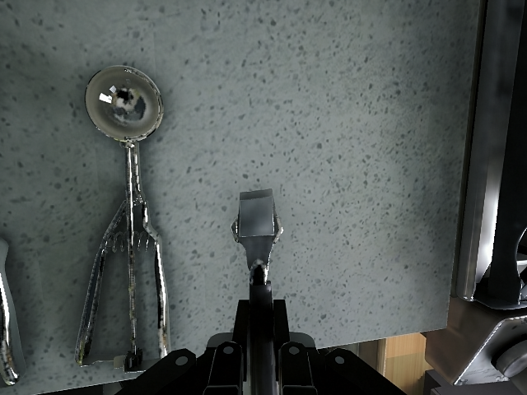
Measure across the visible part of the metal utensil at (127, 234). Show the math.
Physical size ≈ 20.3 cm
Edge pixels: (122, 367), (134, 68)
Apparent size = √((134 − 122)² + (367 − 68)²) = 299 px
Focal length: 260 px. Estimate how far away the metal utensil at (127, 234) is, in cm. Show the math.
Depth = focal length × physical size / apparent size = 260 × 20.3 / 299 = 17.7 cm
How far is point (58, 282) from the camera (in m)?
0.182
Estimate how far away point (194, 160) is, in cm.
18.9
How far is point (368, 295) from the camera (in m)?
0.236
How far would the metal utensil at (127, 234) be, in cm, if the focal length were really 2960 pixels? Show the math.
Depth = focal length × physical size / apparent size = 2960 × 20.3 / 299 = 201.0 cm
